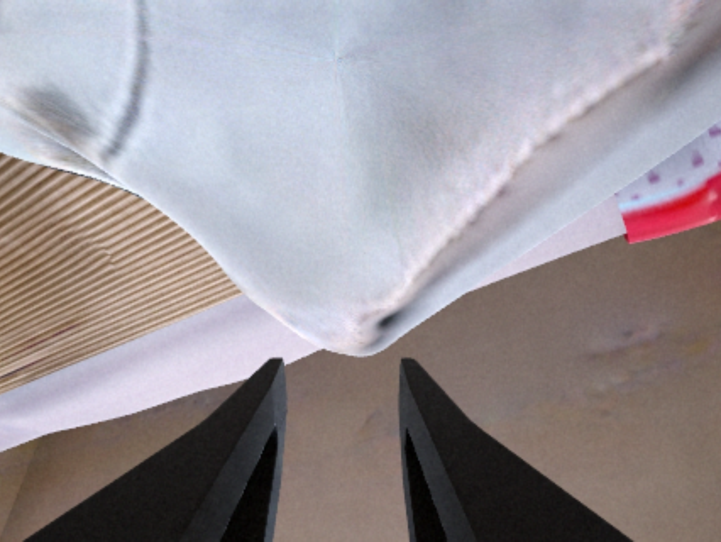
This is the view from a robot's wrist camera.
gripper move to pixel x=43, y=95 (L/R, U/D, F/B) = Left by 0.11 m; up by 0.04 m; forward by 0.10 m.
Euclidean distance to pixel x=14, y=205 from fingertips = 0.35 m.
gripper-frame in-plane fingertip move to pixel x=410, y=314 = Right by 0.04 m; down by 0.09 m.
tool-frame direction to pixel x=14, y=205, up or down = Down.
